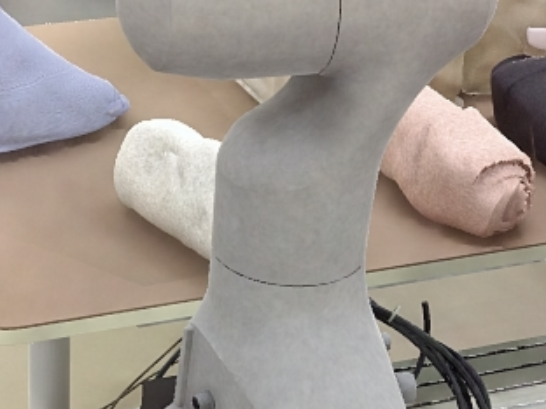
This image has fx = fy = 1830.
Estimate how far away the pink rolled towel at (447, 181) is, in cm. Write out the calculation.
Physical size: about 10.2 cm
Endpoints: (420, 212), (495, 129)
Apparent size = sqrt((495 - 420)^2 + (212 - 129)^2) = 112 px
Depth = focal length * physical size / apparent size = 1830 * 10.2 / 112 = 166.7 cm
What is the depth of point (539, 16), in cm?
187.2
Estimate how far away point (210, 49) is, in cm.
114.1
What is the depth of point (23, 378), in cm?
306.0
